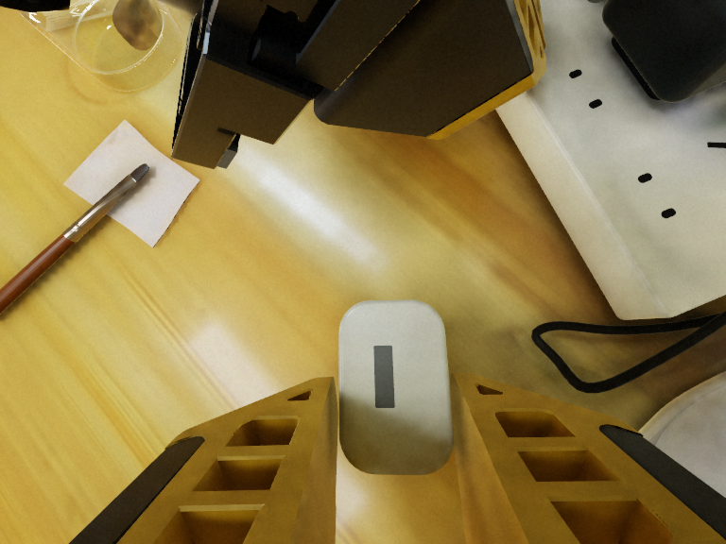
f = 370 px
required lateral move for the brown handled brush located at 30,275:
Left.
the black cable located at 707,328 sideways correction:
Right 98 millimetres.
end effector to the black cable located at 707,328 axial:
26 millimetres.
